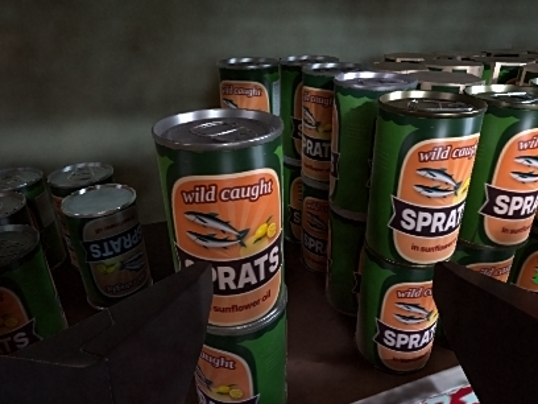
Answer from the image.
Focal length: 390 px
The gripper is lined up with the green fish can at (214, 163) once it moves 4 centimetres left and 2 centimetres up.
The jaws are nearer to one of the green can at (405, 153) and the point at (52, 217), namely the green can at (405, 153).
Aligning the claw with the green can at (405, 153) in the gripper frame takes 5 centimetres right and 2 centimetres up.
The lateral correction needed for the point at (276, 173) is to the left.
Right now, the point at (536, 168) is 17 centimetres from the gripper tips.
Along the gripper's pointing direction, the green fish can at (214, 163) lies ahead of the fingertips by 4 centimetres.
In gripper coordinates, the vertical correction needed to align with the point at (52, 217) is 7 centimetres down.
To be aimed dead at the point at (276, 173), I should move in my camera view up.
